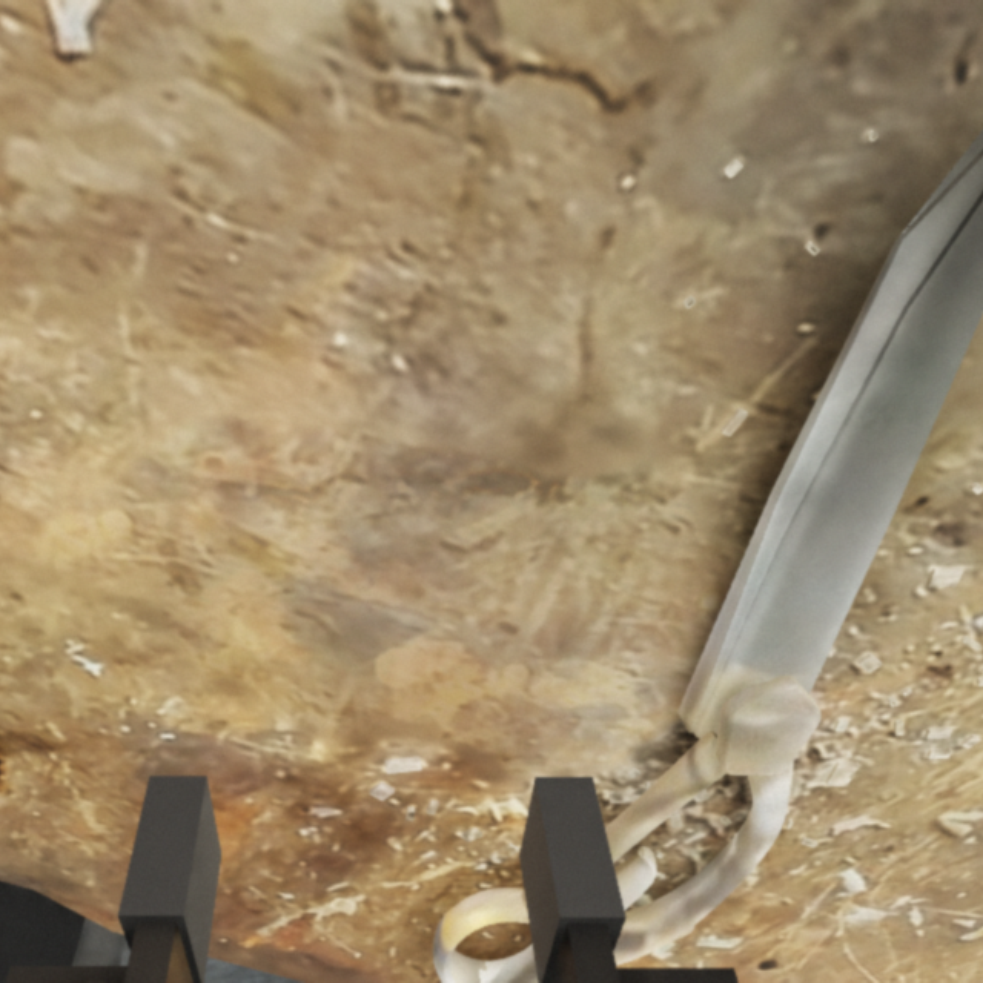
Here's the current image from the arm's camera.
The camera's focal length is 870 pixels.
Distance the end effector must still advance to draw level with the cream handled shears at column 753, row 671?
7.0 cm
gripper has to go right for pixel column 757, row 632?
yes
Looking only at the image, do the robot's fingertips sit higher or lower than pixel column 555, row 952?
higher
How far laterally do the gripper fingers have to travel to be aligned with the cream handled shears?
8.8 cm right
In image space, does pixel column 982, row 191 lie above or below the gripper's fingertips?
above
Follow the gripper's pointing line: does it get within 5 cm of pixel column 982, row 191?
no
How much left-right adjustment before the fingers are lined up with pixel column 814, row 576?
9.1 cm right
